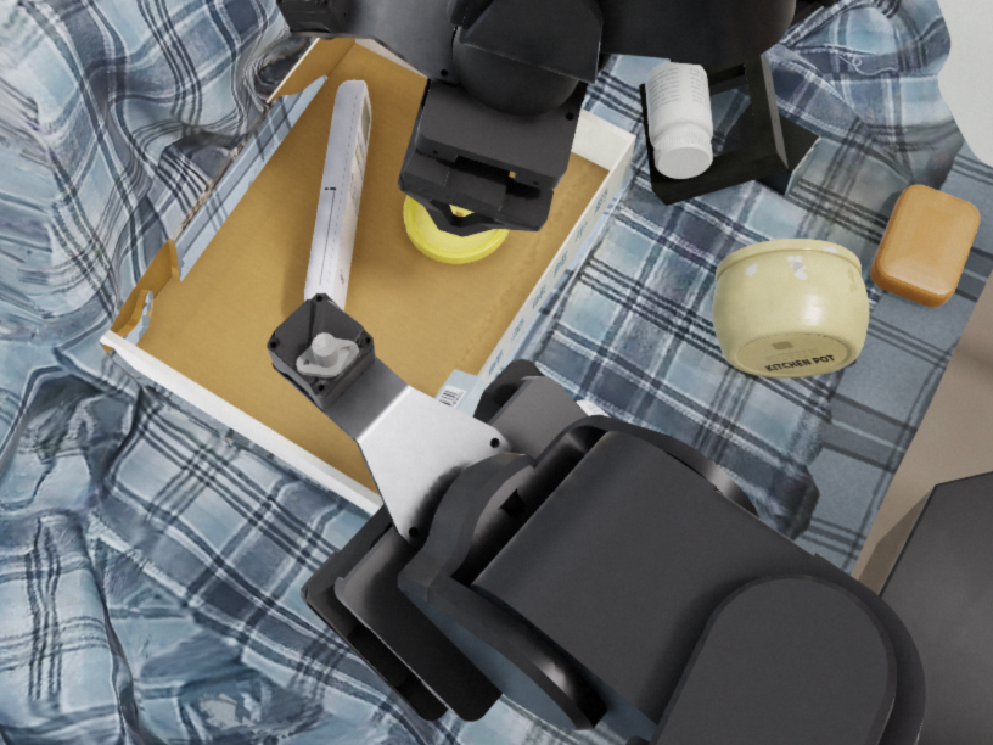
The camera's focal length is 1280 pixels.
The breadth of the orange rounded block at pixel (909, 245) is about 4 centimeters.
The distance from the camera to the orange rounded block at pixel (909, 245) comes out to 67 centimeters.
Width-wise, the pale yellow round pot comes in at 7 centimeters.
